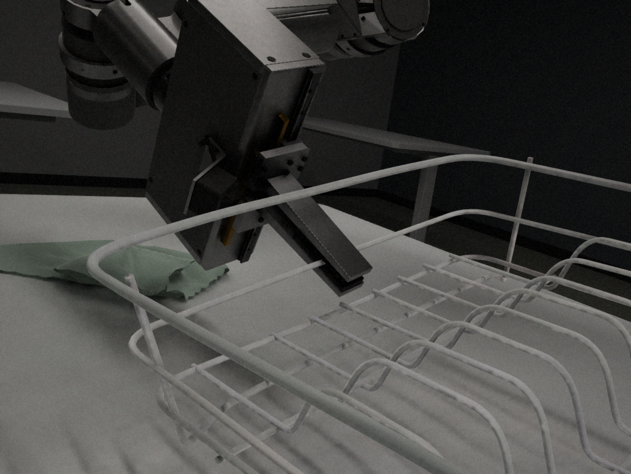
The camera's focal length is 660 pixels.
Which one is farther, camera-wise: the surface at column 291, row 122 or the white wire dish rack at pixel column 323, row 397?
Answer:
the surface at column 291, row 122
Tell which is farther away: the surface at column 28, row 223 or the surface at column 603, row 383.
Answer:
the surface at column 28, row 223
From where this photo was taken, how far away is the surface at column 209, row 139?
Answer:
around 16 inches
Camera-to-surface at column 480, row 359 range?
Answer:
around 21 inches
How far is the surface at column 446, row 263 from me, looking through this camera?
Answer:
around 18 inches
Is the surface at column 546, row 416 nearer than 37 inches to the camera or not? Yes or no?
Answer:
yes
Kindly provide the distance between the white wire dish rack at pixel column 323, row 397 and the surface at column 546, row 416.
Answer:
around 12 inches
